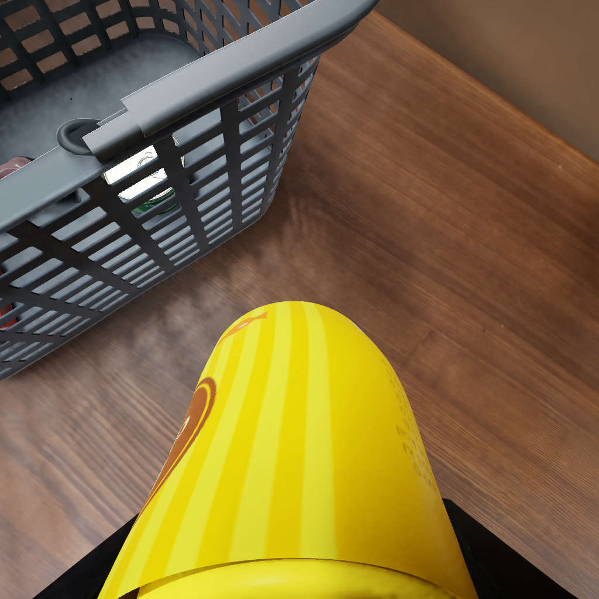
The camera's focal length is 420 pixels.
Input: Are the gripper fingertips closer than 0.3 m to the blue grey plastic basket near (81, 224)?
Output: No
